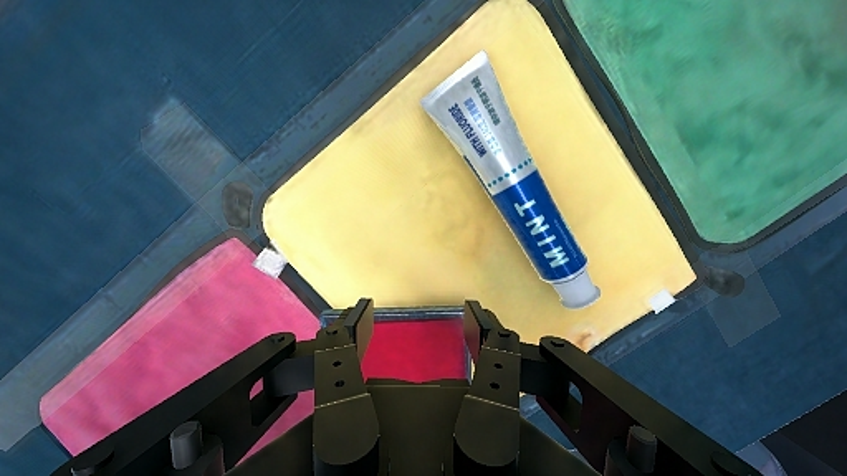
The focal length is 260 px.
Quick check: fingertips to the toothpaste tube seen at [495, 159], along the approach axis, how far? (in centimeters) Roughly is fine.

Measured along the approach axis, the fingertips are short of the toothpaste tube seen at [495, 159] by 4 cm.

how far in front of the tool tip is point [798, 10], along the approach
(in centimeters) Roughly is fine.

The fingertips would come level with point [798, 10] after a forward move of 7 cm.

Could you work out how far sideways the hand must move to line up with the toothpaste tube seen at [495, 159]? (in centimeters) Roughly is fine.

I need to move sideways to line up with the toothpaste tube seen at [495, 159], and the move is 5 cm to the right.

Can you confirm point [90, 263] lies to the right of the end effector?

No

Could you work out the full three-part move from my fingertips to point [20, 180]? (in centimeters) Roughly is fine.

Measured from the fingertips in the gripper frame, point [20, 180] lies 33 cm to the left, 8 cm up and 8 cm forward.

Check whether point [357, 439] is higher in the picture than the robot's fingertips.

No.

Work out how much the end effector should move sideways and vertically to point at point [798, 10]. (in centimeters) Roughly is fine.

The alignment correction needed for point [798, 10] in the tool frame is 28 cm to the right and 21 cm up.

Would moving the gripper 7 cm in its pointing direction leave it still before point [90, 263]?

Yes

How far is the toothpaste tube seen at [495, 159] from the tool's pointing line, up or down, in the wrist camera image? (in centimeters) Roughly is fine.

In the end effector frame, the vertical misalignment between the approach axis and the toothpaste tube seen at [495, 159] is 9 cm up.

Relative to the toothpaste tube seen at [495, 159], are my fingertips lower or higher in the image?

The fingertips are lower in the image.

